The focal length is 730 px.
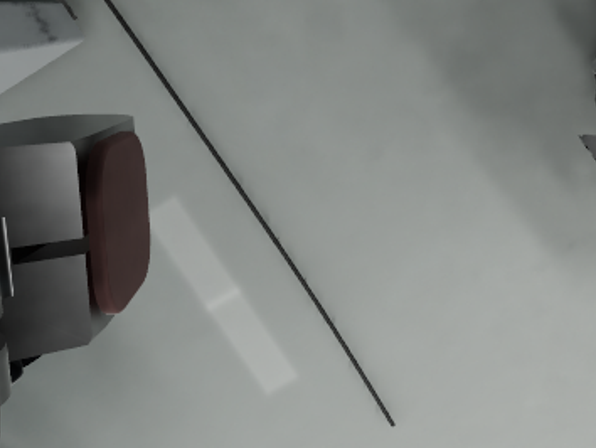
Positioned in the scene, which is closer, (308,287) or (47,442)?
(308,287)

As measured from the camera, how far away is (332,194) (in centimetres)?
110.5

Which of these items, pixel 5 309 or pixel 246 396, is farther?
pixel 246 396

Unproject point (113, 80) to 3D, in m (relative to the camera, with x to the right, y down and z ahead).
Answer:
(-0.263, -0.206, 1.063)

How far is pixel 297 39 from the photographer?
3.414 feet

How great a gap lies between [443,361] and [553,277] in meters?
0.220

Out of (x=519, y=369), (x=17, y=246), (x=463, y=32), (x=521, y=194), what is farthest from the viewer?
(x=519, y=369)

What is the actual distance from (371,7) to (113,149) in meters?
0.956

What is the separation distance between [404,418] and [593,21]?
0.685 metres

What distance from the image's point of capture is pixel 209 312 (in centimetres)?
116.4

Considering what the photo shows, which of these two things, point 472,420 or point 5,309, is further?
point 472,420

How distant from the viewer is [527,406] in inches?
47.28

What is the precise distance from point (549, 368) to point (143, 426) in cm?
66.9

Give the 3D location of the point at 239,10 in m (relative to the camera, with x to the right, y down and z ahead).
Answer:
(-0.081, -0.299, 1.031)

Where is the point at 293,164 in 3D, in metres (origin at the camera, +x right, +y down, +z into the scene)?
(-0.006, -0.089, 1.093)

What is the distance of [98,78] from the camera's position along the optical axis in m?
1.063

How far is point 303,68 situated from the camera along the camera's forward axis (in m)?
1.052

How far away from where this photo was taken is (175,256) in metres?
1.139

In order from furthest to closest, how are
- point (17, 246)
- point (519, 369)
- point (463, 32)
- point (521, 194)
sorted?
point (519, 369)
point (521, 194)
point (463, 32)
point (17, 246)

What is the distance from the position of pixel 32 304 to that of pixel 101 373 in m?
1.139

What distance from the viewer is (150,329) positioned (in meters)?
1.174

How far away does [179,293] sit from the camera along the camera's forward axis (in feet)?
3.793

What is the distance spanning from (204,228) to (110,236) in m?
1.008
